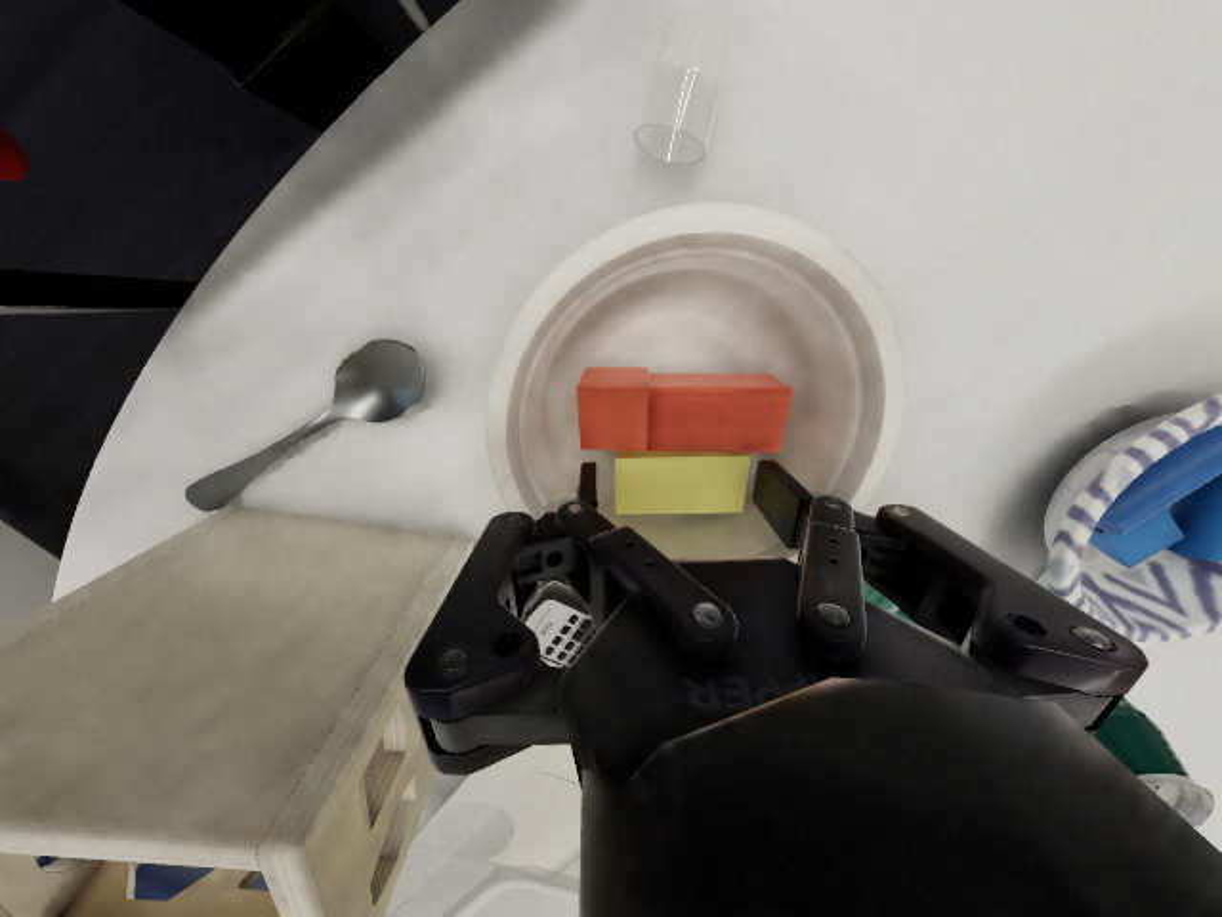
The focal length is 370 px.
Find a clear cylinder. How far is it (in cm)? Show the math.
Location: (699, 65)
Opposite edges: (649, 79), (719, 97)
Apparent span = √((719 - 649)² + (97 - 79)²) = 72 px
Real span ≈ 2.5 cm
Depth = focal length × real span / apparent span = 370 × 2.5 / 72 = 12.8 cm
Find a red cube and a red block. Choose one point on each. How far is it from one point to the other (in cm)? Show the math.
Red cube: at (600, 411), depth ≈ 15.6 cm
Red block: at (682, 421), depth ≈ 16.1 cm
Offset in the image plane ≈ 3.6 cm
Depth offset = 16.1 - 15.6 = 0.5 cm
Total distance = √(offset in the image plane² + depth offset²) = √(3.6² + 0.5²) = 3.6 cm
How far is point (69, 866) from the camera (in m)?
0.16
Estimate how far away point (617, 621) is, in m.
0.08
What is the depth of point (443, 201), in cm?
15.9
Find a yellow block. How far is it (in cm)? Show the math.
Location: (705, 486)
Opposite edges: (614, 482), (746, 482)
Apparent span = 746 - 614 = 132 px
Real span ≈ 5.9 cm
Depth = focal length × real span / apparent span = 370 × 5.9 / 132 = 16.5 cm
